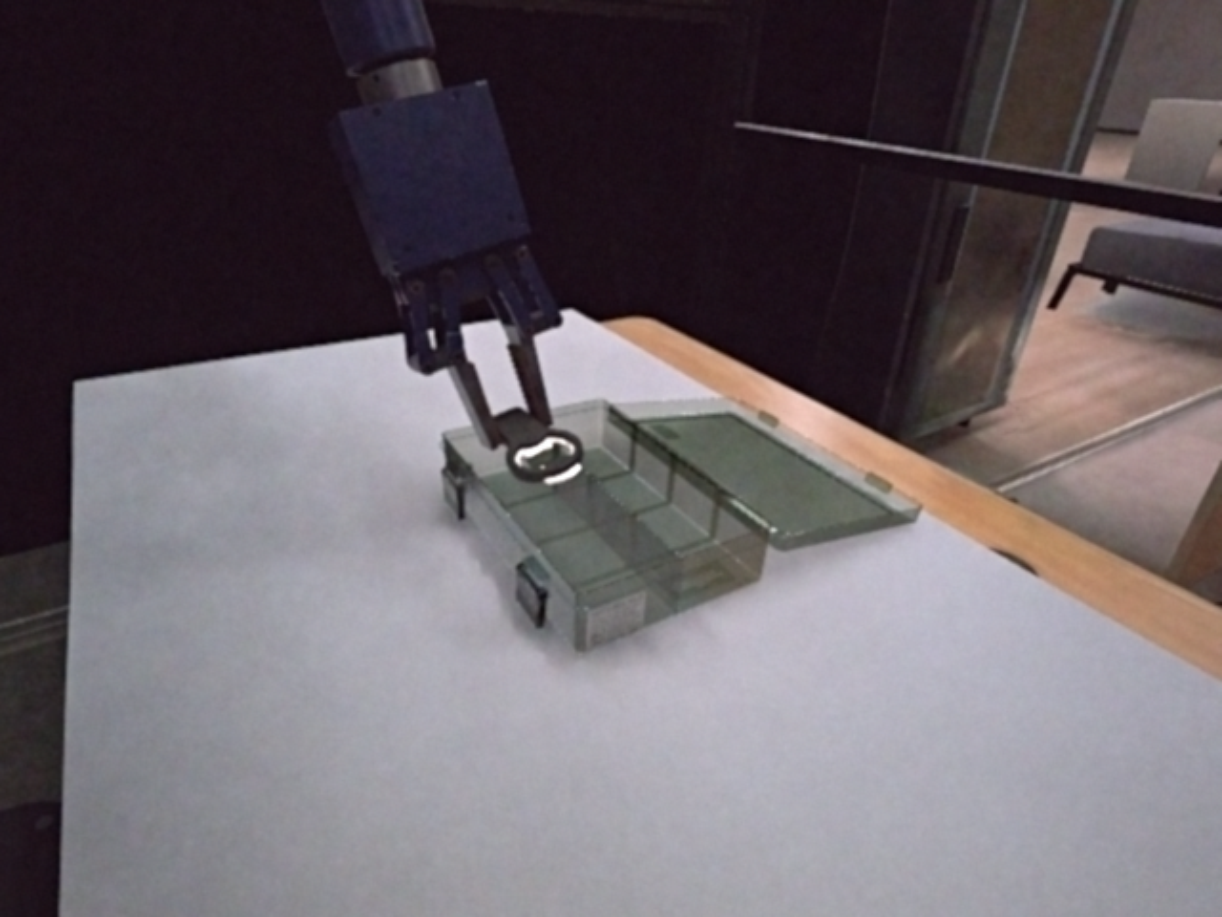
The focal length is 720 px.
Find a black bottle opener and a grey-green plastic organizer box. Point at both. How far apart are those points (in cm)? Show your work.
Black bottle opener: at (529, 430), depth ≈ 44.1 cm
Grey-green plastic organizer box: at (713, 484), depth ≈ 45.0 cm
Difference across the image ≈ 11.8 cm
Depth difference = 45.0 − 44.1 = 0.9 cm
Total distance = √(difference across the image² + depth difference²) = √(11.8² + 0.9²) = 11.8 cm
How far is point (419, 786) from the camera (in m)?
0.302
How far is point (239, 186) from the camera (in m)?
1.352
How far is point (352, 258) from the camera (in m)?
1.516
